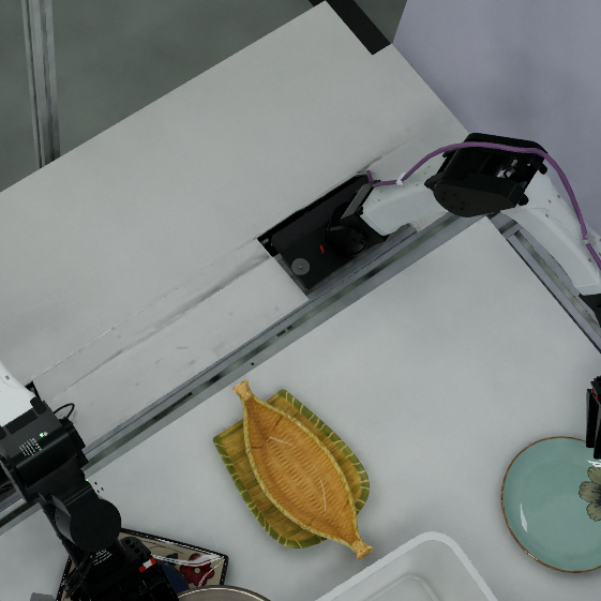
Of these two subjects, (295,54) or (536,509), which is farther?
(295,54)

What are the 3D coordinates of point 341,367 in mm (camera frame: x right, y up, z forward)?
(60, -100, 2139)

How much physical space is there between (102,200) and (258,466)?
0.481 m

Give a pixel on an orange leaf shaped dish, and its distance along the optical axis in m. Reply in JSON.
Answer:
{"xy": [296, 469], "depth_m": 2.048}

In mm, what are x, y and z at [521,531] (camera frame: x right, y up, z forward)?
(315, -330, 2066)

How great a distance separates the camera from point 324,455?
2044 mm

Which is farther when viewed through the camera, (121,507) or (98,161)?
(98,161)

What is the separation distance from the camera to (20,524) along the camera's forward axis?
1994 millimetres

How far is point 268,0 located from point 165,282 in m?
1.293

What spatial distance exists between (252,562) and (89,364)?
37.0cm

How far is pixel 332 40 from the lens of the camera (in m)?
2.344

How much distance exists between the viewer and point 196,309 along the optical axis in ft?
7.030

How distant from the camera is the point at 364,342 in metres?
2.159

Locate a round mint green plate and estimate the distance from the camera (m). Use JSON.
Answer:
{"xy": [573, 536], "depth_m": 2.080}

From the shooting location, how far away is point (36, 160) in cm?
233.2

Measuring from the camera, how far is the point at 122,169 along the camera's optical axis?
2.210 meters

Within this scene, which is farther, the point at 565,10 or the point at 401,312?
the point at 401,312

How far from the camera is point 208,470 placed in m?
2.056

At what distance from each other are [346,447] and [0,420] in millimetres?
626
